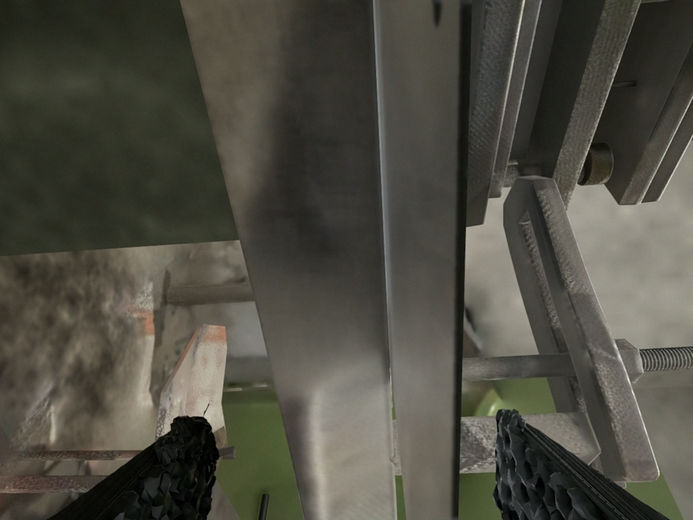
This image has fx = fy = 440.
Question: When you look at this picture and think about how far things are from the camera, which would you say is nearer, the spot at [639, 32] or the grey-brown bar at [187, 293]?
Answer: Going with the spot at [639, 32].

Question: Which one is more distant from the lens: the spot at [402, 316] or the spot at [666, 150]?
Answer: the spot at [666, 150]

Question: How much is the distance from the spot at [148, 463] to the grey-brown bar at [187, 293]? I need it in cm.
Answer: Straight line: 183.8 centimetres.

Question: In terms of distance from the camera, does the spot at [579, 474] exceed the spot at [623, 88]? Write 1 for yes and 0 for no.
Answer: 0

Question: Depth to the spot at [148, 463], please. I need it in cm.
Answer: About 6.9 centimetres from the camera.

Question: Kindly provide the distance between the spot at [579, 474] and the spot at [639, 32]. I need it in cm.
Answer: It's about 45.4 centimetres.

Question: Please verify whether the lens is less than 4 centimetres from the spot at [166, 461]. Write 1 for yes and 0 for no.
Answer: 0

